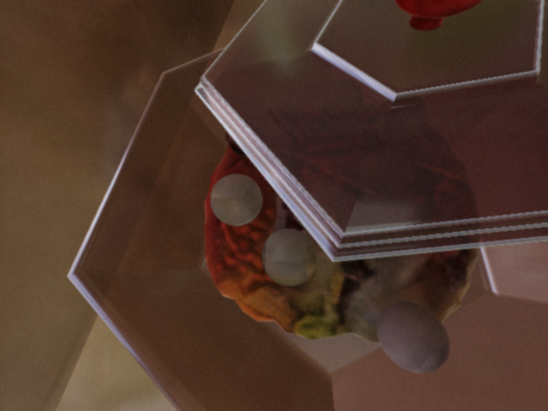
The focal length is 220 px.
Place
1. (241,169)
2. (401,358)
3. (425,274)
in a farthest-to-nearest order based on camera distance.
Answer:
1. (241,169)
2. (425,274)
3. (401,358)

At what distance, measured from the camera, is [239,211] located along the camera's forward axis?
104 millimetres

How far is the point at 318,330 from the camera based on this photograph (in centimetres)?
10.9

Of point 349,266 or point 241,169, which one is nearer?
point 349,266

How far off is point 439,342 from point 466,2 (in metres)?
0.136

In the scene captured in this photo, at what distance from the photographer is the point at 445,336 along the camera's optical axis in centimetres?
8.8

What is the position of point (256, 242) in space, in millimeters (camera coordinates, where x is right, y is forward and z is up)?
(-10, 125, -21)

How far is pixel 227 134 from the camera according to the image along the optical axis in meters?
0.134

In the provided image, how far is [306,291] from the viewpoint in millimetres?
112

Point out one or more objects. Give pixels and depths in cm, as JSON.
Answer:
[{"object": "sweet", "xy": [406, 325], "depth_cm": 8.9}]

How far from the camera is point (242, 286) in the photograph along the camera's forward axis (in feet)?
0.389

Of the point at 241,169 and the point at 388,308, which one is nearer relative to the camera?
the point at 388,308

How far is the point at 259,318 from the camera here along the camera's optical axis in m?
0.117

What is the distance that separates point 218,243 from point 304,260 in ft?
0.197

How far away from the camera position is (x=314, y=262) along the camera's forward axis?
0.100m

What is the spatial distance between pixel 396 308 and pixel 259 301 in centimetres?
6.4

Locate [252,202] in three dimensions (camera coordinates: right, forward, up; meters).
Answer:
(-0.010, 0.106, 0.001)

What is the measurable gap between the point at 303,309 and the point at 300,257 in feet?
0.113
